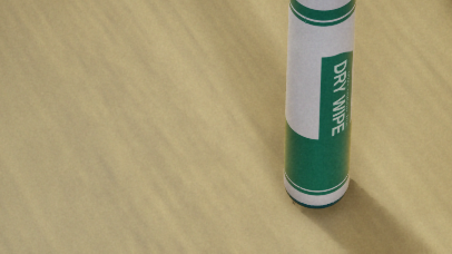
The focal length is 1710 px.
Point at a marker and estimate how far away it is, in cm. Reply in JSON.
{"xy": [308, 155], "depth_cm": 46.7}
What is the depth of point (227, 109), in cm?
51.0
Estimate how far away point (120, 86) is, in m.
0.515
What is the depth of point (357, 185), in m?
0.492
